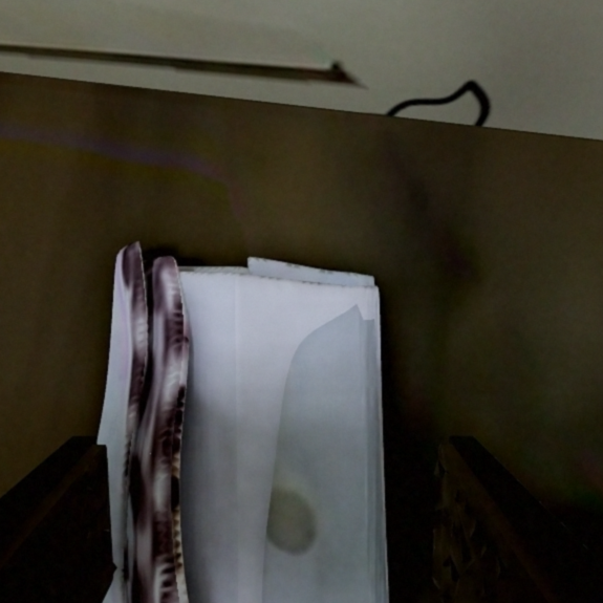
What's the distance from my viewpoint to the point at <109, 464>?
That's 114 mm.
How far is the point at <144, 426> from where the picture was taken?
About 115 mm from the camera.
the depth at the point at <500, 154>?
It's about 139 mm away.
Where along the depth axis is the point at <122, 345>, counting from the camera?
123 mm, roughly.
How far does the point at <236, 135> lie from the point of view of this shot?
The point at <236, 135> sits about 147 mm away.
